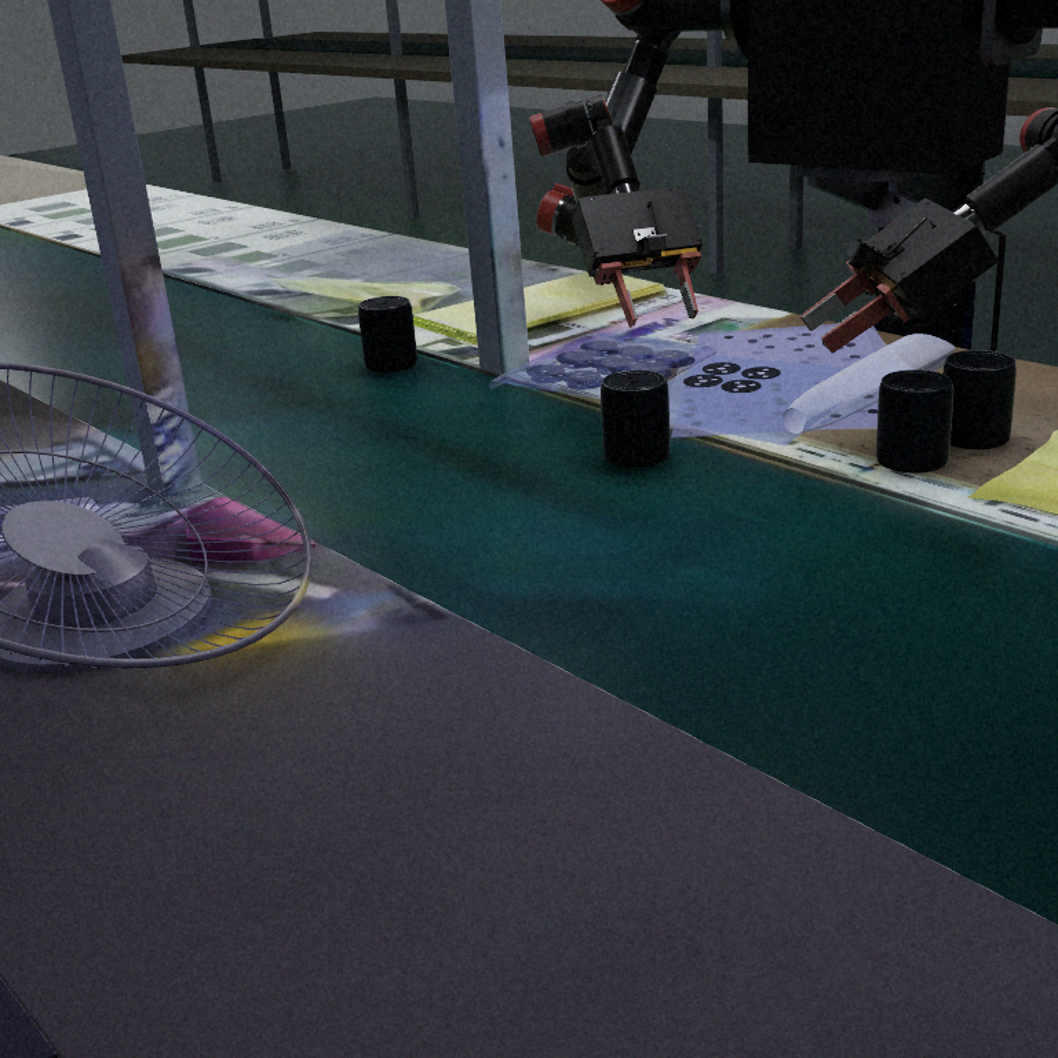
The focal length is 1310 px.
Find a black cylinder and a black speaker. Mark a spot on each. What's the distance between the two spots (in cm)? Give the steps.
Black cylinder: at (623, 437), depth ≈ 133.9 cm
Black speaker: at (900, 429), depth ≈ 126.4 cm
Difference across the image ≈ 26.1 cm
Depth difference = 133.9 − 126.4 = 7.5 cm
Total distance = √(difference across the image² + depth difference²) = √(26.1² + 7.5²) = 27.2 cm
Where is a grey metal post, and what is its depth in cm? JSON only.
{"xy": [474, 75], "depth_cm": 149.0}
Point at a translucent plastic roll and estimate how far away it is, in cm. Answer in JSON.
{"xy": [816, 408], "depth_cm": 136.5}
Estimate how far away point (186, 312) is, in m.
2.062
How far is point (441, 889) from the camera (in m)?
0.771
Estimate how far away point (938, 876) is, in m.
0.753
